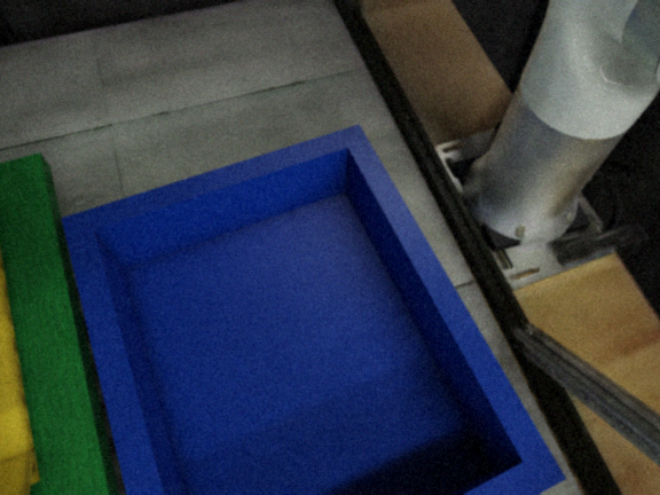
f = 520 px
Prompt: So how far away from us is the board located at (75,393) in this picture?
Options: 0.605 m | 0.239 m | 0.381 m | 0.962 m
Response: 0.381 m

Prompt: So how much further back is point (494,21) than point (228,431), then?
Options: 2.954 m | 1.589 m | 0.855 m | 0.460 m
Response: 0.460 m

Prompt: What's the depth of point (655,282) in this frame?
Options: 2.009 m | 0.964 m
Response: 0.964 m

Prompt: What's the z-distance of point (232,346) from the camera?
Options: 0.234 m | 0.468 m | 0.117 m | 0.936 m
Response: 0.468 m

